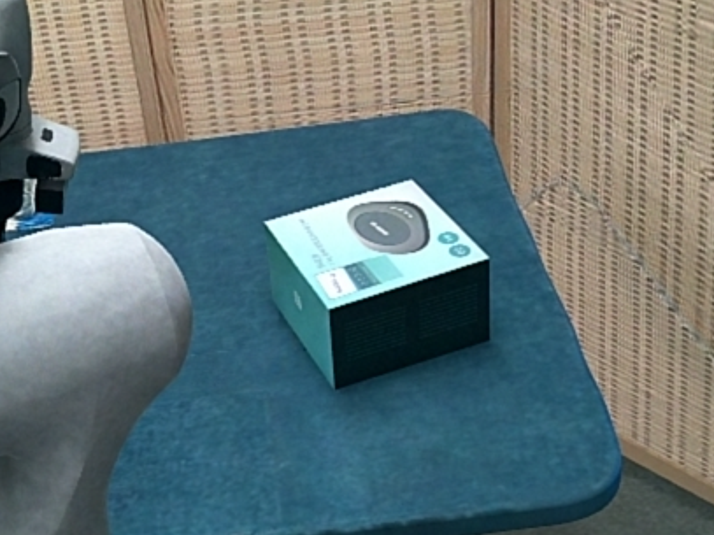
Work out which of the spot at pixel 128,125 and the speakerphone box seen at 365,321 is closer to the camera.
The speakerphone box seen at 365,321
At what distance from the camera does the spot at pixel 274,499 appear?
1.11 m
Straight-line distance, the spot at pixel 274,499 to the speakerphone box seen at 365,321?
0.19 m
